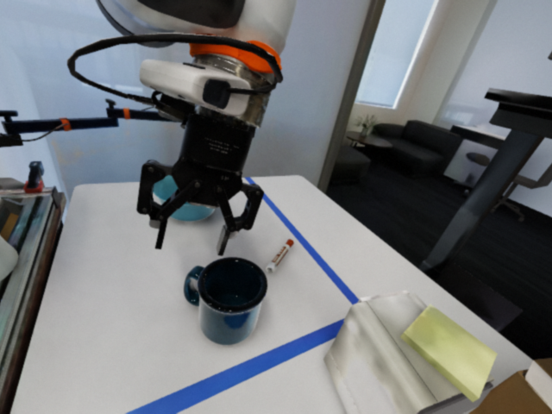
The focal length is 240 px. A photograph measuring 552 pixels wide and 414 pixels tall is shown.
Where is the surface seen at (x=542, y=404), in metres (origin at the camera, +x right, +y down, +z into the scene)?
(0.298, 0.220, 0.265)

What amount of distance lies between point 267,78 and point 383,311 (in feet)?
1.008

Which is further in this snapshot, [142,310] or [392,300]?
[142,310]

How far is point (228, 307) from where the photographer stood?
323 mm

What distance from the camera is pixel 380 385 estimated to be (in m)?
0.266

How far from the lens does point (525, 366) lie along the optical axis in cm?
43.4

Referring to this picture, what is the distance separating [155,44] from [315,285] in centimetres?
47.7

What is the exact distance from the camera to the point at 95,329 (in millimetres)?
357

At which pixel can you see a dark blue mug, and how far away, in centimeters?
[218, 304], 32.5 centimeters

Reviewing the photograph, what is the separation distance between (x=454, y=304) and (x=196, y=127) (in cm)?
63.8

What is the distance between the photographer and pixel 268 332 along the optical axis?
0.401 meters

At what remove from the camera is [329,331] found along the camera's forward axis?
1.385 ft

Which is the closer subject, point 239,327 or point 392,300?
point 392,300

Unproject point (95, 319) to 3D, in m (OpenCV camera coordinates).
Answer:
(-0.274, 0.172, 0.369)

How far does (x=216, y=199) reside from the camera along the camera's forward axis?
298 mm

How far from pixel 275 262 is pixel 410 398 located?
324 millimetres

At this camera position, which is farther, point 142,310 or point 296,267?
point 296,267

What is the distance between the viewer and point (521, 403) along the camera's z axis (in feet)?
0.929
